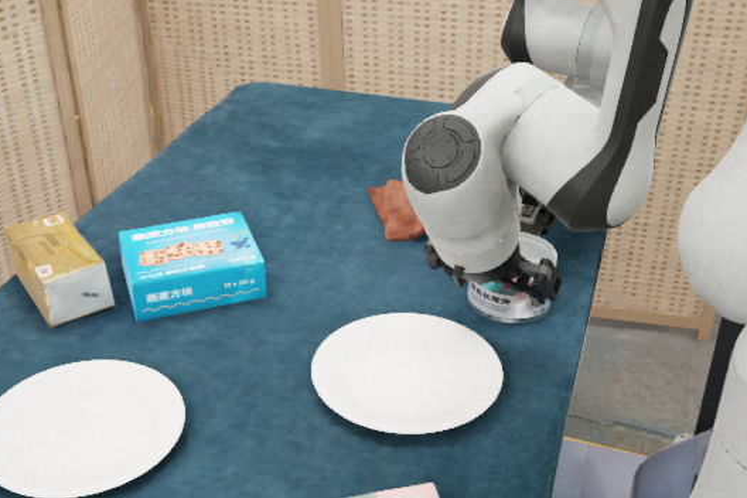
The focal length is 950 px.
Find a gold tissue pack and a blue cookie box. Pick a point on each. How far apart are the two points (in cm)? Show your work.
Gold tissue pack: at (74, 289), depth ≈ 111.6 cm
Blue cookie box: at (174, 263), depth ≈ 114.8 cm
Offset in the image plane ≈ 11.6 cm
Depth offset = 114.8 - 111.6 = 3.2 cm
Total distance = sqrt(offset in the image plane^2 + depth offset^2) = sqrt(11.6^2 + 3.2^2) = 12.0 cm
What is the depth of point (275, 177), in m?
1.458
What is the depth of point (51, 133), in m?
1.782
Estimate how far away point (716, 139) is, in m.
2.040
